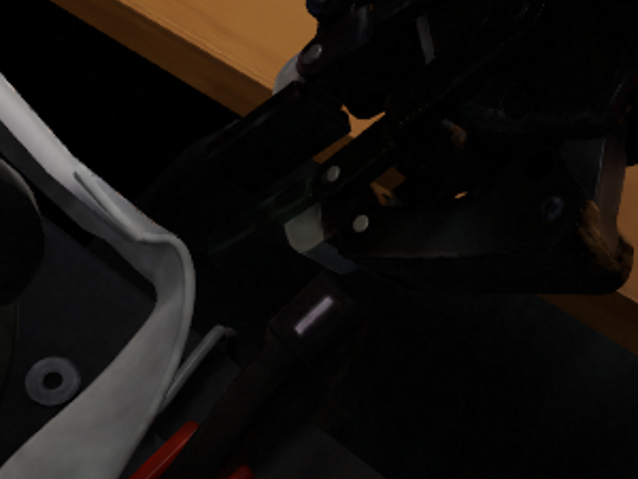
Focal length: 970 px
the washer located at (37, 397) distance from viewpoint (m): 0.339
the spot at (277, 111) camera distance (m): 0.265
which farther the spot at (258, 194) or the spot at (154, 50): spot at (258, 194)
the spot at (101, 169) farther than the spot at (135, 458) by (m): 1.026
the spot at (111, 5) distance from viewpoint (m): 0.458
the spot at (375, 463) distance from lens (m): 1.250
